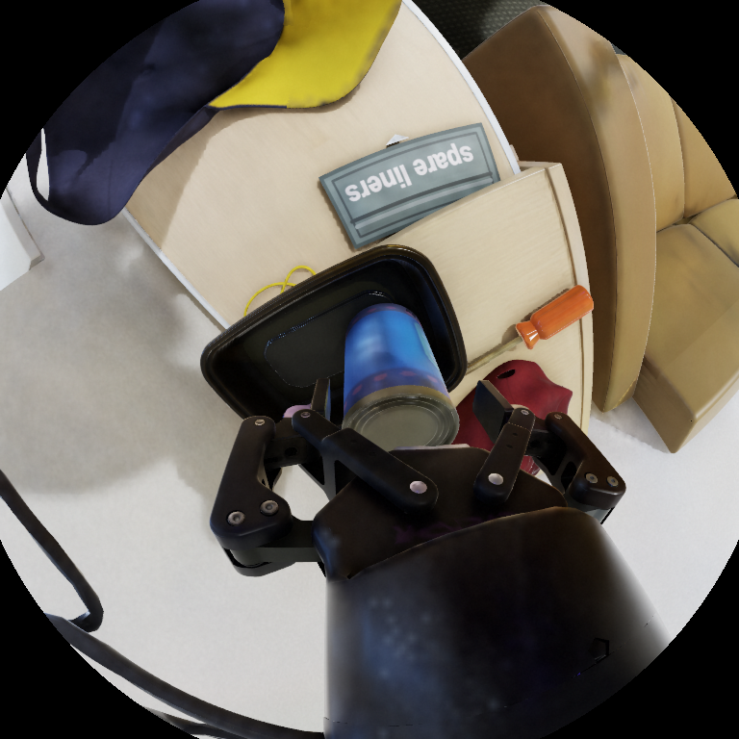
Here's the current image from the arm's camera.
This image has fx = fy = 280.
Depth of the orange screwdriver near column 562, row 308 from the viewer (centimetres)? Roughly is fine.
22

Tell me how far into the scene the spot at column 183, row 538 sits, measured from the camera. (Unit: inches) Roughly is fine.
9

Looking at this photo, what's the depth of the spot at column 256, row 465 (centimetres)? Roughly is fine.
8

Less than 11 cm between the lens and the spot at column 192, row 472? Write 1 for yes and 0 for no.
0

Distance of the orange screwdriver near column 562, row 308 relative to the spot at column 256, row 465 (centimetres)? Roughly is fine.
28

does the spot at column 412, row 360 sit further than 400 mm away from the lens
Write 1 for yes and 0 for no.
0

